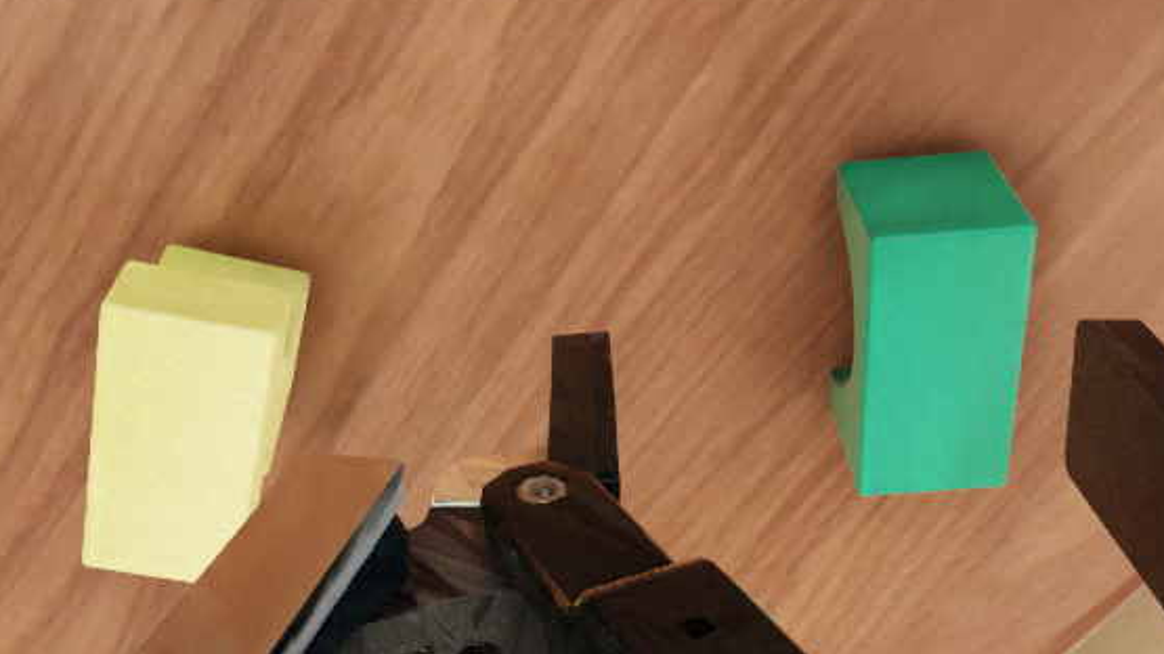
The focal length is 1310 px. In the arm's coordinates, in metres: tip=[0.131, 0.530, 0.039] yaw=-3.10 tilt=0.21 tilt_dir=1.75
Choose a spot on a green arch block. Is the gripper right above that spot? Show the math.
Green arch block: at (938, 428)
Spot straight below the gripper: (738, 99)
Offset right in the picture ≈ 0.035 m
Offset up in the picture ≈ -0.056 m
Picture right, in the arm's axes = (cos(yaw), sin(yaw)) = (cos(-3.10), sin(-3.10)) = (-0.999, -0.042)
Picture up, in the arm's axes = (-sin(yaw), cos(yaw)) = (0.042, -0.999)
Move = offset right × picture right + offset up × picture up = 0.035 × (-0.999, -0.042) + (-0.056) × (0.042, -0.999) = (-0.037, 0.054) m
Goal = tip + move = (0.131, 0.530) + (-0.037, 0.054) = (0.094, 0.584) m
Length of the move = √((-0.037)² + 0.054²) = 0.065 m
Lined up (within 0.02 m)? 0.065 ≥ 0.02, so no
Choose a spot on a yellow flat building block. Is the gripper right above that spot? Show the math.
Yellow flat building block: at (183, 336)
Spot straight below the gripper: (738, 99)
Offset right in the picture ≈ -0.098 m
Offset up in the picture ≈ -0.016 m
Picture right, in the arm's axes = (cos(yaw), sin(yaw)) = (cos(-3.10), sin(-3.10)) = (-0.999, -0.042)
Picture up, in the arm's axes = (-sin(yaw), cos(yaw)) = (0.042, -0.999)
Move = offset right × picture right + offset up × picture up = -0.098 × (-0.999, -0.042) + (-0.016) × (0.042, -0.999) = (0.097, 0.020) m
Goal = tip + move = (0.131, 0.530) + (0.097, 0.020) = (0.228, 0.550) m
Length of the move = √(0.097² + 0.020²) = 0.099 m
Lined up (within 0.02 m)? 0.099 ≥ 0.02, so no
